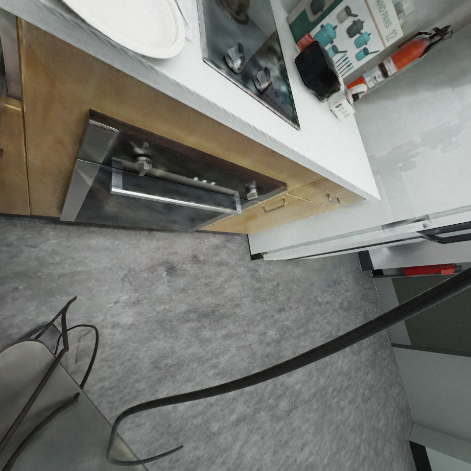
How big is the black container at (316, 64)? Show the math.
Physical span ~ 21.3 cm
Edge pixels: (297, 43), (335, 95)
Span in pixels = sqrt((335 - 297)**2 + (95 - 43)**2) = 64 px
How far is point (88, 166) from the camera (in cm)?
46.4
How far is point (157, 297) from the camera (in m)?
1.09
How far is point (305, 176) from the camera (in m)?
0.68
